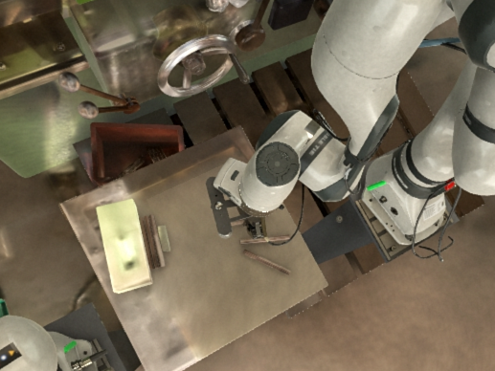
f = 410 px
(1) please estimate depth for the short ball lever at (84,107)
Options: 381.4 centimeters | 90.2 centimeters | 784.3 centimeters | 185.4 centimeters
Solution: 90.2 centimeters
(2) please estimate depth for the handwheel
Options: 97.2 centimeters | 148.9 centimeters
Solution: 97.2 centimeters
(3) please estimate depth for the control lever at (250,32)
Options: 71.0 centimeters | 104.3 centimeters
Solution: 104.3 centimeters
